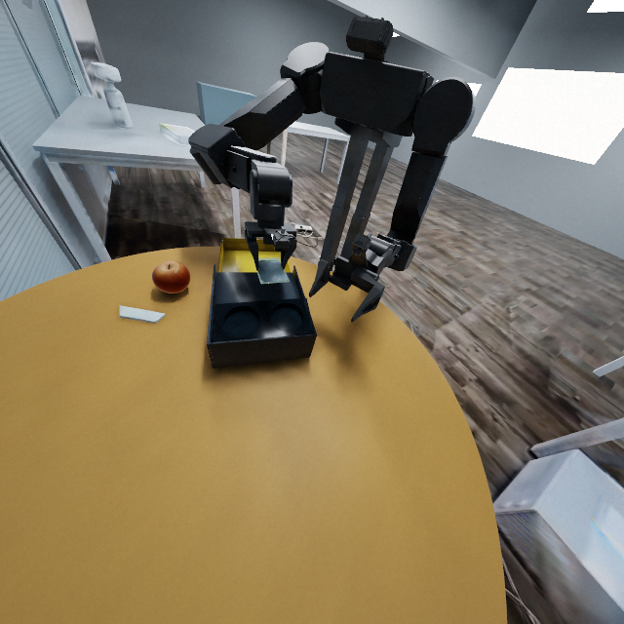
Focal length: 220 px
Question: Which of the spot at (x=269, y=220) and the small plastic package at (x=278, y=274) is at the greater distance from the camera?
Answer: small plastic package at (x=278, y=274)

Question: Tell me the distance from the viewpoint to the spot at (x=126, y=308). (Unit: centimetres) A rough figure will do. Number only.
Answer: 50

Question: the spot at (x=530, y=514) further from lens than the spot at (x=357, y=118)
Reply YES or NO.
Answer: YES

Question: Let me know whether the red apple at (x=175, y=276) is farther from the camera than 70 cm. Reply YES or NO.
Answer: NO

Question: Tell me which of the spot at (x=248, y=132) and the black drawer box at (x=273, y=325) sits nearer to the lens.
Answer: black drawer box at (x=273, y=325)

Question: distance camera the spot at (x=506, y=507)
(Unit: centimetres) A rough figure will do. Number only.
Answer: 93

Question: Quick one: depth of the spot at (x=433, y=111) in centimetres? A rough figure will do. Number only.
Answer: 51

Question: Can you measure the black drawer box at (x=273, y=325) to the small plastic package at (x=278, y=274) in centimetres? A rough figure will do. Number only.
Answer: 12

